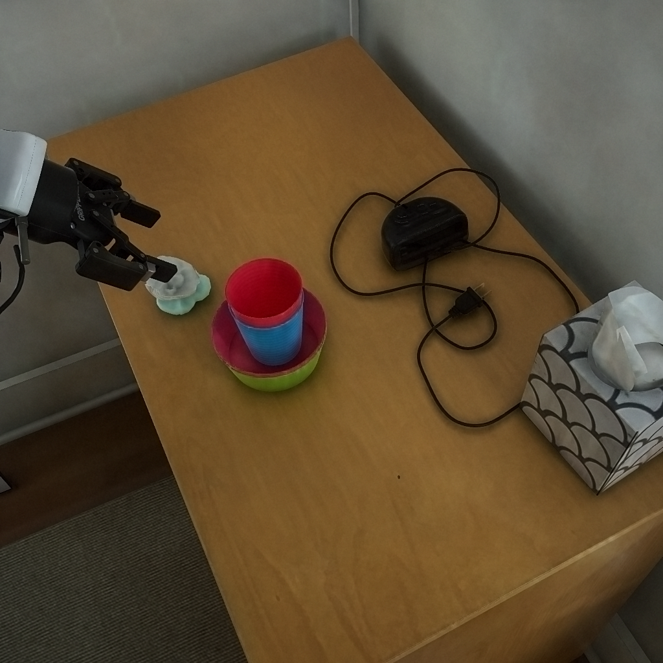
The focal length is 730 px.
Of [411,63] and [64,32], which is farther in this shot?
[411,63]

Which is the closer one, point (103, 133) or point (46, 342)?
point (103, 133)

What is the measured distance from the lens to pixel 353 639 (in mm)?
620

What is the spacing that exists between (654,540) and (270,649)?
433mm

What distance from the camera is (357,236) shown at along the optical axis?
88.0 centimetres

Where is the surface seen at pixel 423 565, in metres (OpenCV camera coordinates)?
(0.082, 0.210, 0.652)

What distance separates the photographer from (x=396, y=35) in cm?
108.5

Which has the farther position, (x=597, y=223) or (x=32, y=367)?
(x=32, y=367)

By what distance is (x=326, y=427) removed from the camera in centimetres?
73.6

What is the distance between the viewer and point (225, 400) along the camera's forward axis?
29.92 inches

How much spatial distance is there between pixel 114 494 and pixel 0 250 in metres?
0.56

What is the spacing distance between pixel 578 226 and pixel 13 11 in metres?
0.77

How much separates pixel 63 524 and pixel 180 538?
9.63 inches

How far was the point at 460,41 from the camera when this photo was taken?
3.055 feet

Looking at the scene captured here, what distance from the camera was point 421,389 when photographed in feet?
2.48

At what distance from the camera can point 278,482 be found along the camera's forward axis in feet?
2.31

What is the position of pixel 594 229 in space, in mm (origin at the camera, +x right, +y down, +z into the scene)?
(298, -116, 825)
